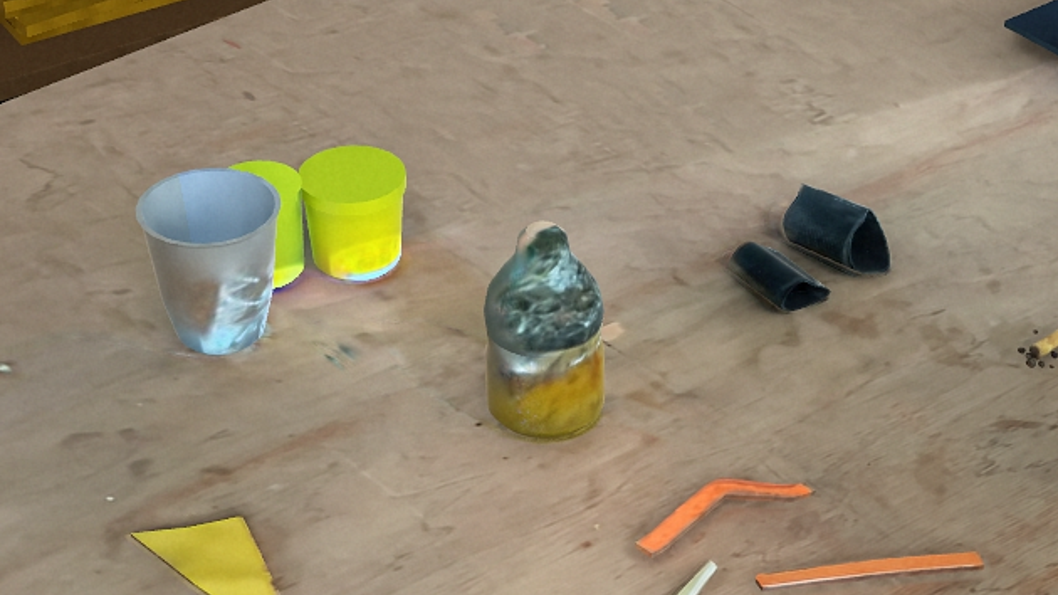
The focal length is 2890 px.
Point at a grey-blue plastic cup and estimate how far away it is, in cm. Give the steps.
Pixel: (187, 242)
Opposite edges: (208, 168), (208, 354)
Size in the image = 354 − 168 = 186 px
Actual size ≈ 9.7 cm
Depth = focal length × actual size / size in the image = 2890 × 9.7 / 186 = 150.7 cm
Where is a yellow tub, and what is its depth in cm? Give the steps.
Pixel: (338, 197)
Opposite edges: (352, 146), (352, 280)
Size in the image = 280 − 146 = 134 px
Actual size ≈ 7.4 cm
Depth = focal length × actual size / size in the image = 2890 × 7.4 / 134 = 159.6 cm
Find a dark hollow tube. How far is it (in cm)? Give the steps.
Pixel: (808, 222)
Opposite edges: (789, 206), (889, 251)
Size in the image = √((889 − 789)² + (251 − 206)²) = 110 px
Actual size ≈ 6.1 cm
Depth = focal length × actual size / size in the image = 2890 × 6.1 / 110 = 160.3 cm
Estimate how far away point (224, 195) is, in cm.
151.0
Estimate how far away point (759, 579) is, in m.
1.366
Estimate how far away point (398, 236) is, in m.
1.566
